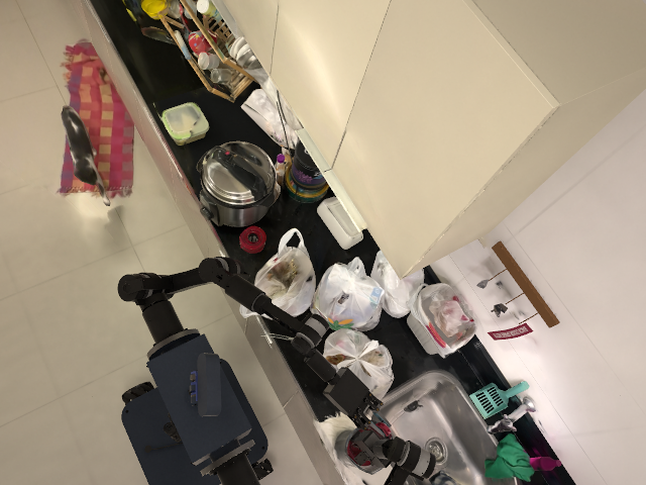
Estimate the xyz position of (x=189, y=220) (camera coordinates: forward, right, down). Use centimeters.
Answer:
(248.6, -65.1, -10.6)

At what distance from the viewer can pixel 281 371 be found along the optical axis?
2.003 m

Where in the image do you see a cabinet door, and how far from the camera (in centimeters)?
(315, 75), 131.5 centimeters

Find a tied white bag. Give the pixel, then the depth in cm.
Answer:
(342,285), 168.8 cm

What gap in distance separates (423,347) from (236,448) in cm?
74.7

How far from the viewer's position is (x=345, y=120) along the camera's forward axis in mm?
1275

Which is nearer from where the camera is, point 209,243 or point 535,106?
point 535,106

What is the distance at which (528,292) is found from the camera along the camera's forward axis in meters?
1.421

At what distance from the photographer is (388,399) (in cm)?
174.6

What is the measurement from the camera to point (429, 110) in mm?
979

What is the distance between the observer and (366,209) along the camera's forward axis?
4.494ft

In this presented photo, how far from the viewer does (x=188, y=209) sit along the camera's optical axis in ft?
7.792

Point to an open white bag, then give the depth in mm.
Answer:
(289,293), 1677 mm

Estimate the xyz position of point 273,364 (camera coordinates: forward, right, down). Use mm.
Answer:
(2093, -205, 498)

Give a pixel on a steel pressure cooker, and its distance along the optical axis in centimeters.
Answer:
(215,206), 175.2 centimeters

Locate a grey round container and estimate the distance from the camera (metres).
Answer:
(345,437), 1.612 metres

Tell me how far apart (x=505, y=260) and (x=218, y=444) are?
94.6 centimetres

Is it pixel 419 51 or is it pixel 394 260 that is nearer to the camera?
pixel 419 51

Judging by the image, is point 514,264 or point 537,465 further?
point 537,465

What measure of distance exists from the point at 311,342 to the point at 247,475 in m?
0.422

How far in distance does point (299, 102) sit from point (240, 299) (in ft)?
1.931

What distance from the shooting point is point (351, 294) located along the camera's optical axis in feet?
5.550
